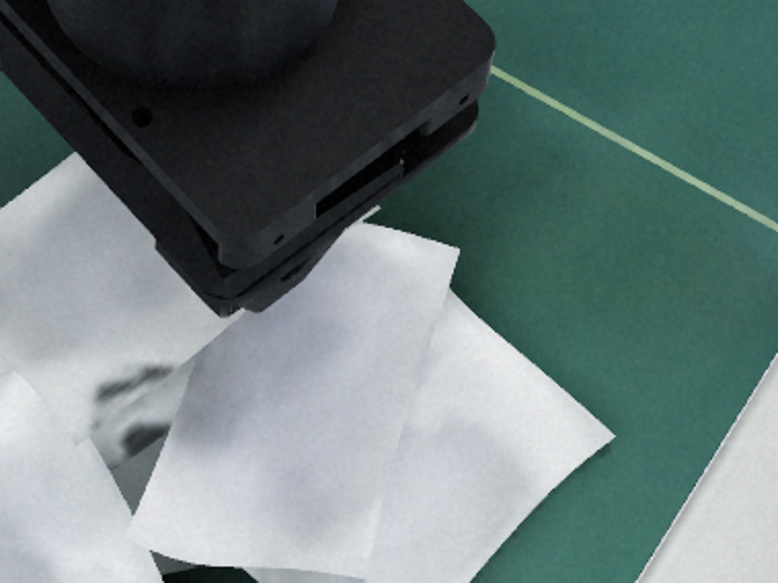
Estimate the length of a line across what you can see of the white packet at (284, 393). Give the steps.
Real size ≈ 5.2 cm
Edges: (193, 368), (402, 427)
Size in the image = sqrt((402 - 193)^2 + (427 - 368)^2) = 217 px
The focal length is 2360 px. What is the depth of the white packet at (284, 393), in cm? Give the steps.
Depth = focal length * real size / size in the image = 2360 * 5.2 / 217 = 56.6 cm
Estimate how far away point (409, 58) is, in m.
0.429
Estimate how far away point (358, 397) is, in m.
0.560
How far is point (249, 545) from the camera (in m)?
0.545
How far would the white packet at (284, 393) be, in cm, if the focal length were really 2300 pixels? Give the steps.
Depth = focal length * real size / size in the image = 2300 * 5.2 / 217 = 55.1 cm
